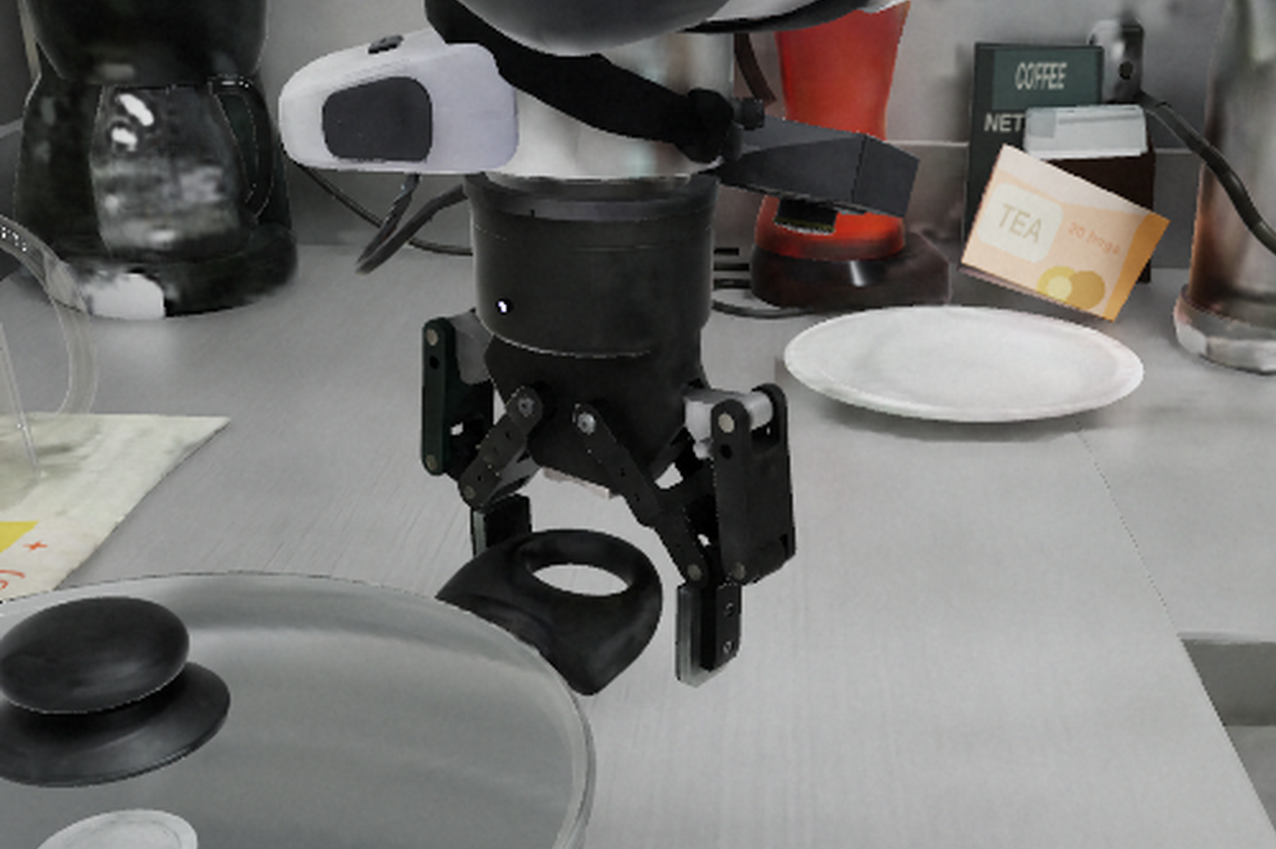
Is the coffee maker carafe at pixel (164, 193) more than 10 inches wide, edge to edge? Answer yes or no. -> No
